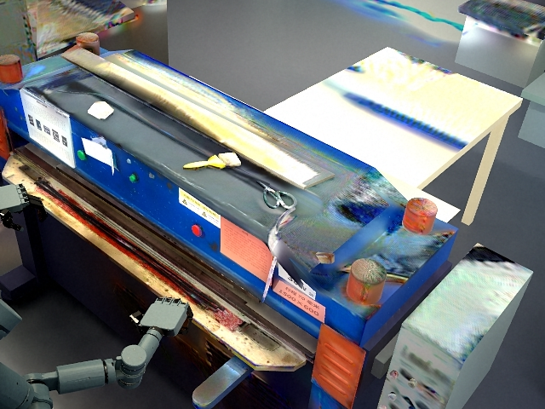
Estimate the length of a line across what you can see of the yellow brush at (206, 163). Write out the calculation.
Real span ≈ 17.5 cm
Endpoints: (183, 168), (238, 158)
Apparent span = √((238 − 183)² + (168 − 158)²) = 56 px
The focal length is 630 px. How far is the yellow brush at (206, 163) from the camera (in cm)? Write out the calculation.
Depth = focal length × real span ÷ apparent span = 630 × 17.5 ÷ 56 = 196.9 cm
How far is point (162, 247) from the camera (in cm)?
211.5
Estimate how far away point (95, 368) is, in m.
1.514
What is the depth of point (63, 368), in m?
1.493
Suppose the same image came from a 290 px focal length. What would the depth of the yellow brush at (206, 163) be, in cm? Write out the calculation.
Depth = focal length × real span ÷ apparent span = 290 × 17.5 ÷ 56 = 90.6 cm
